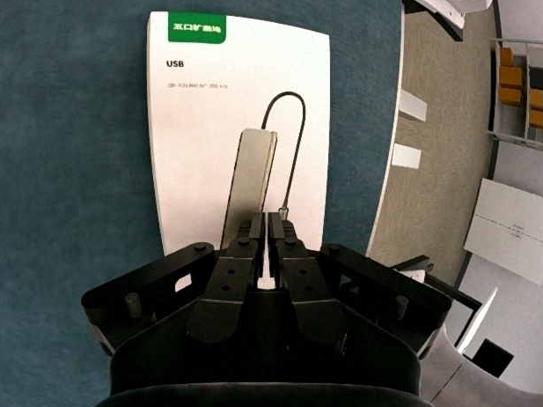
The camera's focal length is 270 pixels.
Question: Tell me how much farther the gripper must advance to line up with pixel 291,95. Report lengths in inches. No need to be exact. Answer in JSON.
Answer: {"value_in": 1}

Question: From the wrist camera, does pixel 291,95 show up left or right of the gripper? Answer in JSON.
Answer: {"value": "right"}

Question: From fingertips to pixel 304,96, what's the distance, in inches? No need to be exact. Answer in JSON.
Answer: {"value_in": 3}

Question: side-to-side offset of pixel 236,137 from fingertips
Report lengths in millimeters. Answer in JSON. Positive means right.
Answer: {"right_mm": -17}

